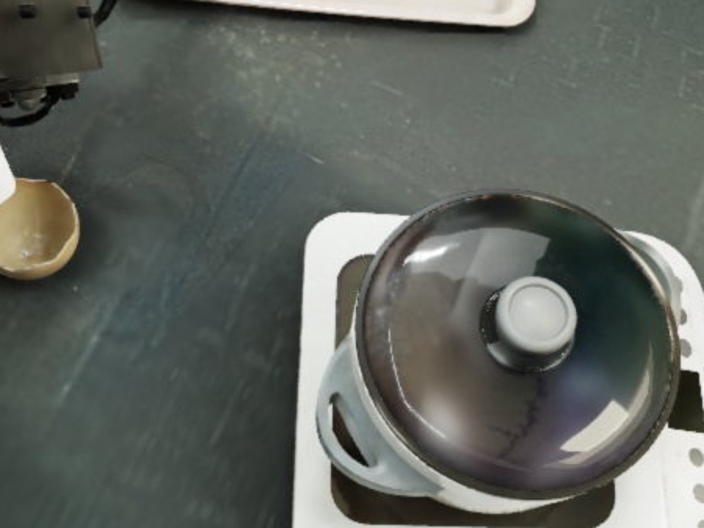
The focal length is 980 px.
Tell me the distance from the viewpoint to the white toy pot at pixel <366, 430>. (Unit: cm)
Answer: Roughly 33.1 cm.
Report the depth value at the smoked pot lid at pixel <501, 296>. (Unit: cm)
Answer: Roughly 31.9 cm.
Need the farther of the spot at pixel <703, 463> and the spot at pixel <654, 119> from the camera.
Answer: The spot at pixel <654, 119>.
